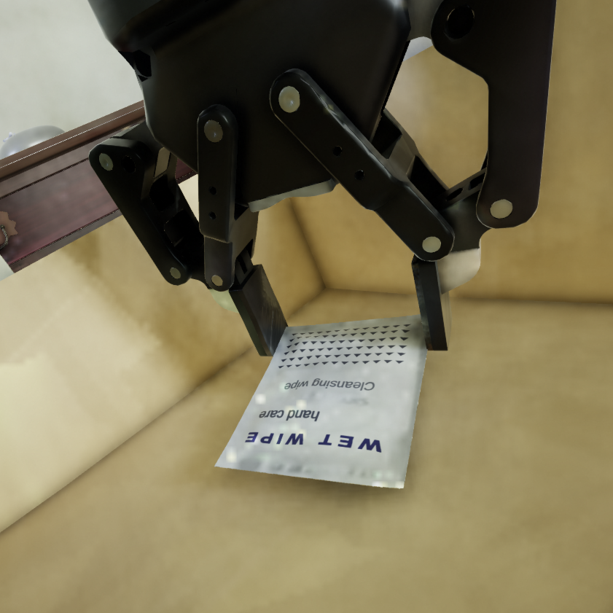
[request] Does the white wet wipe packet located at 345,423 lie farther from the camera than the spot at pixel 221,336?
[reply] No
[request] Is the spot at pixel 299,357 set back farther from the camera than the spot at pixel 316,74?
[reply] Yes
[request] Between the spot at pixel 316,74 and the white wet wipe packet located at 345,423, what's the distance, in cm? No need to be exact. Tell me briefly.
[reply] About 10cm.
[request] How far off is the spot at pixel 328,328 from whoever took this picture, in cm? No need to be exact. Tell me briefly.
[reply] Depth: 19cm.
